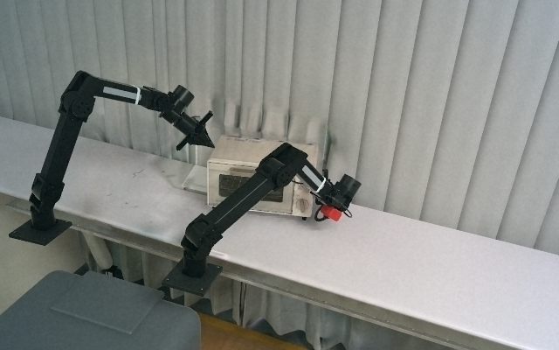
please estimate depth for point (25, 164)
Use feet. 6.6 ft.
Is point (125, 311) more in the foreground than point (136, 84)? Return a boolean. True
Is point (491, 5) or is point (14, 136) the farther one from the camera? Point (14, 136).
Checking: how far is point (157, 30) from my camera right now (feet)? 6.2 ft.
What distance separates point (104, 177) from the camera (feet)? 6.4 ft.
